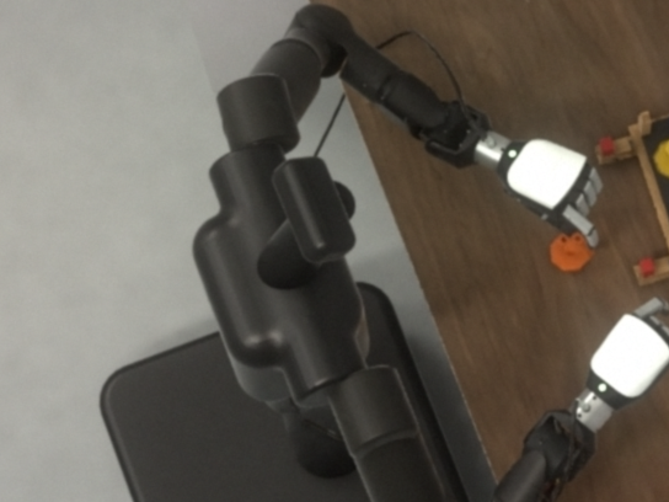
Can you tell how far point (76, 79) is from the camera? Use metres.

about 5.50 m

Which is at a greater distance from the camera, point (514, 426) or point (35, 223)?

point (35, 223)

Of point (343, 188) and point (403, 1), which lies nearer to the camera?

point (343, 188)

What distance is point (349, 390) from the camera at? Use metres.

about 4.11 m

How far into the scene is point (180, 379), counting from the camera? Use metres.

about 5.12 m

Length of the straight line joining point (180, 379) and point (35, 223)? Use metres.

about 0.47 m

